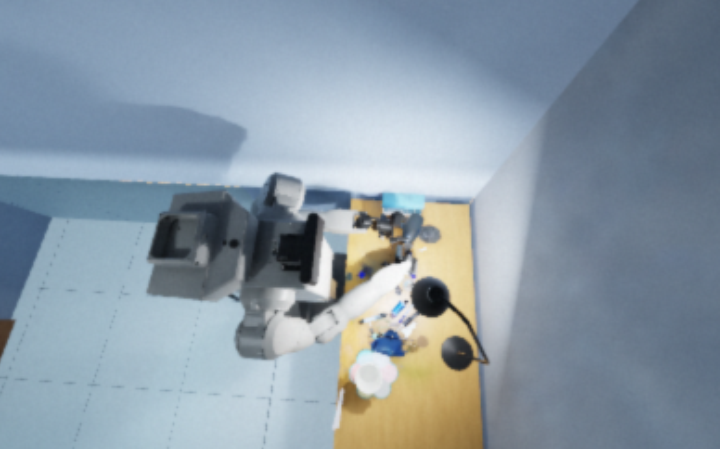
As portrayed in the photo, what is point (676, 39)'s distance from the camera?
500 millimetres

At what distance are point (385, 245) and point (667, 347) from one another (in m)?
1.117

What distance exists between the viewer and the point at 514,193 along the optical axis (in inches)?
43.85

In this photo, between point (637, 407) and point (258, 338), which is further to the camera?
point (258, 338)

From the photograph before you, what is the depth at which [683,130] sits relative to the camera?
48.8cm

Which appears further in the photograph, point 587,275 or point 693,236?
point 587,275

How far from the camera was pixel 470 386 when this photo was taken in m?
1.374

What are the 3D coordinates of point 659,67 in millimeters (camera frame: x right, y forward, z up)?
(530, 532, 279)

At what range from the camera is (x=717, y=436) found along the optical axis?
1.442 feet

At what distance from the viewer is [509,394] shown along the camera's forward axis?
3.654 feet

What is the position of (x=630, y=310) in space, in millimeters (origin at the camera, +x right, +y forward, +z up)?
(510, 593, -162)

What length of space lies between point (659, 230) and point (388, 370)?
1136 mm

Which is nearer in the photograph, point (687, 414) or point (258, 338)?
point (687, 414)

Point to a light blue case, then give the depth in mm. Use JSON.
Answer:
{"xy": [409, 201], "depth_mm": 1572}

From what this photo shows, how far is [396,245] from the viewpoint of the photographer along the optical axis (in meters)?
1.558

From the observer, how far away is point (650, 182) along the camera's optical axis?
55.0 cm

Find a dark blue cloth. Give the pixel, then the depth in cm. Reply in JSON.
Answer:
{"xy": [381, 344], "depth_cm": 140.8}

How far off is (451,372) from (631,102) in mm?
1193

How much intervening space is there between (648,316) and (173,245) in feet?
3.288
